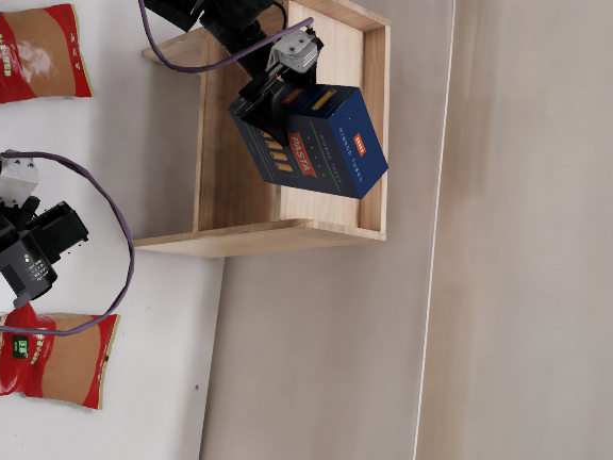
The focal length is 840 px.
Calculate the distance from the surface at (158, 404) to the blue pasta box at (325, 121).
[A] 145 centimeters [B] 81 centimeters [C] 25 centimeters [D] 45 centimeters
=> [B]
Depth-wise, how much farther is the surface at (211, 125) than the blue pasta box at (325, 121)?
[A] 26 centimeters [B] 118 centimeters [C] 43 centimeters [D] 71 centimeters
=> [C]
Can you tell how far the surface at (166, 315) is from the camera?
[A] 170 centimeters [B] 105 centimeters
=> [A]
Could you estimate how far the surface at (158, 404) is from the camera?
[A] 167 centimeters [B] 98 centimeters
=> [A]
